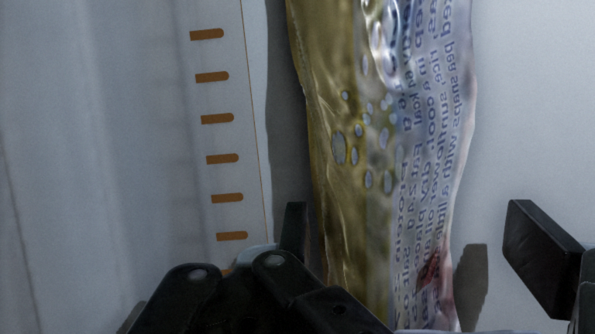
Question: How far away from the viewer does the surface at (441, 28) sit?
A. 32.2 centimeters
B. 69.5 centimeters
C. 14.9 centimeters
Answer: C.

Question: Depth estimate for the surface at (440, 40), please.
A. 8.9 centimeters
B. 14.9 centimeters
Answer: B.

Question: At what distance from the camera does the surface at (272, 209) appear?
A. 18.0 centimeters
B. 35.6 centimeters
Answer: A.

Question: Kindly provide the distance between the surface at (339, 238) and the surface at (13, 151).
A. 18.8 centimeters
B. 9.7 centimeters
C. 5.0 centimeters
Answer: B.

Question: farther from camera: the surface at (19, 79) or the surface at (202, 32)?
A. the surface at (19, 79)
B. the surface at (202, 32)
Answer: B.

